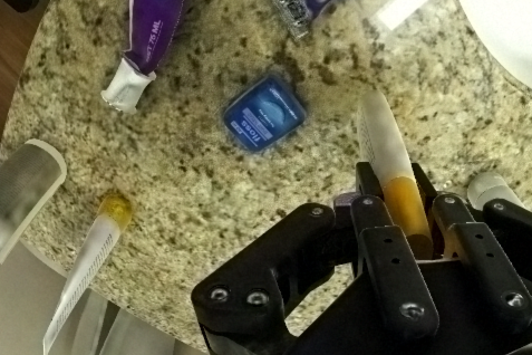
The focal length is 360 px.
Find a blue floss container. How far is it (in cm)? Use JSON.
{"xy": [255, 109], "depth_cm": 24.3}
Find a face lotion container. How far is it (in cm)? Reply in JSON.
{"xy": [381, 137], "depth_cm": 15.9}
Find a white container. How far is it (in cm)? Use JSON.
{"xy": [87, 253], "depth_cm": 24.7}
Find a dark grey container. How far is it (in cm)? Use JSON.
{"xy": [3, 220], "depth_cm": 20.4}
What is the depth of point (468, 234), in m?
0.10
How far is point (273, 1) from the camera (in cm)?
21.0
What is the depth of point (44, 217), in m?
0.33
